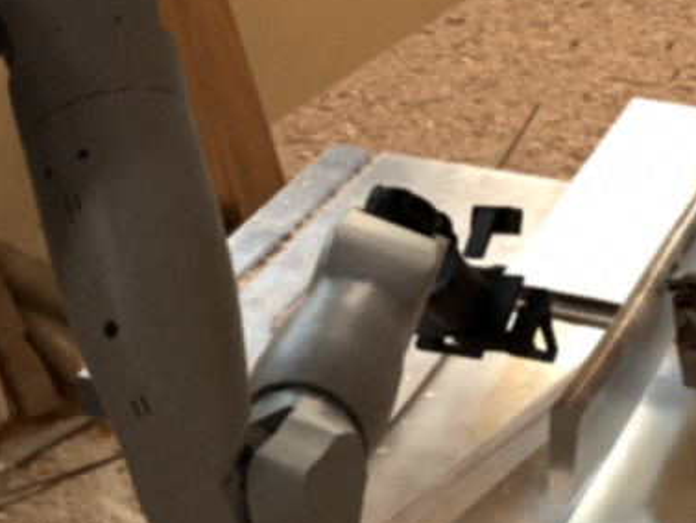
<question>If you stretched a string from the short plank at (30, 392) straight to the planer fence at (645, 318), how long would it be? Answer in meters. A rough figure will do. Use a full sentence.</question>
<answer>The distance separating the short plank at (30, 392) and the planer fence at (645, 318) is roughly 2.0m.</answer>
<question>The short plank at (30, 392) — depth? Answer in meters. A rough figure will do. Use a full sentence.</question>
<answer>The range from the camera to the short plank at (30, 392) is 3.3m.</answer>
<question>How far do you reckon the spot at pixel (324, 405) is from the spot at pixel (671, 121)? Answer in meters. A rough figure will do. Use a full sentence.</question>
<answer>The spot at pixel (324, 405) and the spot at pixel (671, 121) are 1.3m apart.</answer>
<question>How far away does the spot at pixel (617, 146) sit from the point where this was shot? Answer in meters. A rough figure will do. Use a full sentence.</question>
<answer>The spot at pixel (617, 146) appears at a camera distance of 2.2m.</answer>
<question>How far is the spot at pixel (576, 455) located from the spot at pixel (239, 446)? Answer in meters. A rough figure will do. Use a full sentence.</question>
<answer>The spot at pixel (239, 446) lies at a distance from the spot at pixel (576, 455) of about 0.5m.</answer>
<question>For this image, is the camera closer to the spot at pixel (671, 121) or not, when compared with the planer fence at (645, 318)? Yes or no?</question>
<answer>No</answer>
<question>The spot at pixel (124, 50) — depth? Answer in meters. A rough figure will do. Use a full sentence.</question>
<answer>The estimated depth of the spot at pixel (124, 50) from the camera is 1.1m.</answer>
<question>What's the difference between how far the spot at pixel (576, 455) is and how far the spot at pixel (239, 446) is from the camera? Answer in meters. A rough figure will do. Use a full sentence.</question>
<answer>Behind the spot at pixel (239, 446), at a greater camera distance, sits the spot at pixel (576, 455), by 0.4m.</answer>
